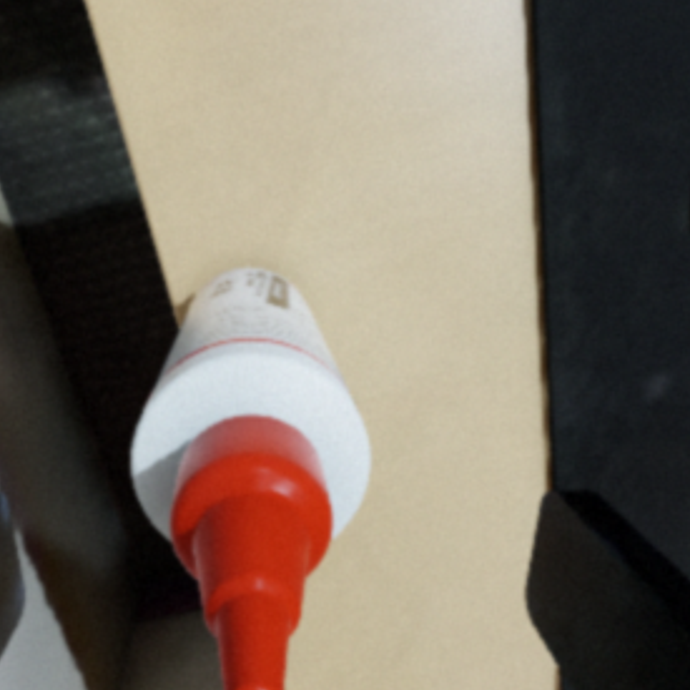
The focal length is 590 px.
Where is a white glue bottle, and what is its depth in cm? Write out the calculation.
Position in the image: (287, 372)
Edge pixels: (146, 403), (356, 403)
Span in the image = 356 - 146 = 210 px
Actual span ~ 3.4 cm
Distance = focal length * actual span / span in the image = 590 * 3.4 / 210 = 9.6 cm
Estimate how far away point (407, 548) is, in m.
0.23
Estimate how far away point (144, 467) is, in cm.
9.9
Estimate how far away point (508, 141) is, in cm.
17.7
